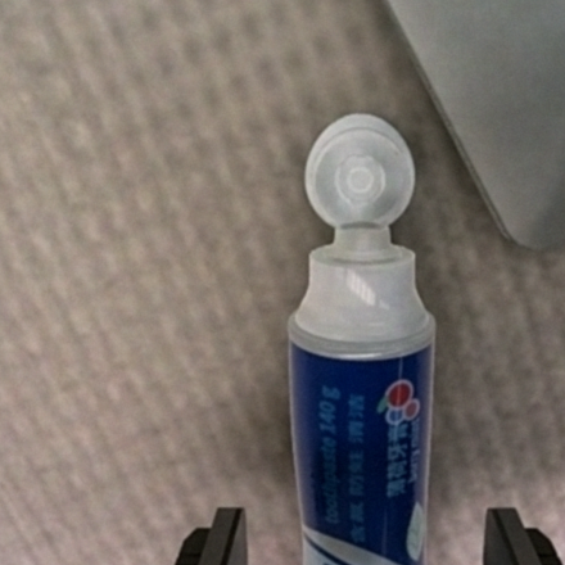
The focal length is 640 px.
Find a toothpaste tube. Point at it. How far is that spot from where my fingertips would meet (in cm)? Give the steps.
Where the fingertips would meet: at (365, 538), depth: about 17.2 cm
Toothpaste tube: at (337, 444), depth: about 15.8 cm
Ahead = object depth - fingertip depth = 15.8 - 17.2 = -1.4 cm
Right of the fingertips: about -0.8 cm
Down from the fingertips: about -2.8 cm
Straight-line distance = sqrt(ahead^2 + right^2 + down^2) = sqrt((-1.4)^2 + (-0.8)^2 + (-2.8)^2) = 3.2 cm
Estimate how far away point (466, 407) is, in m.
0.199
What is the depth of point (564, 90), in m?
0.156
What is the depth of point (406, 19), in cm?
15.3
